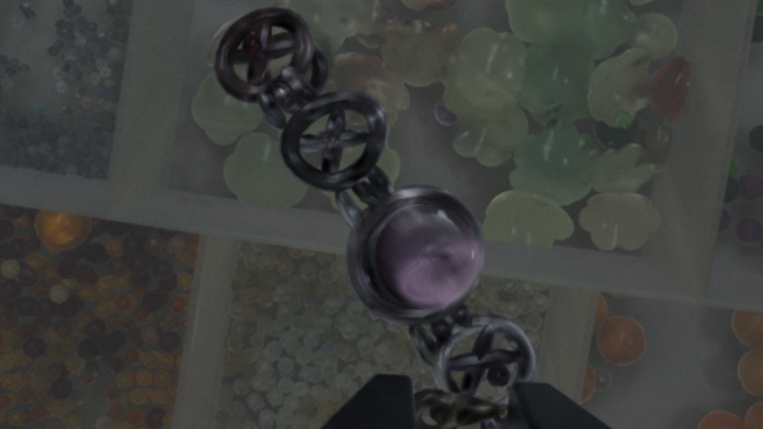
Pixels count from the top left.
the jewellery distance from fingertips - 0.03 m
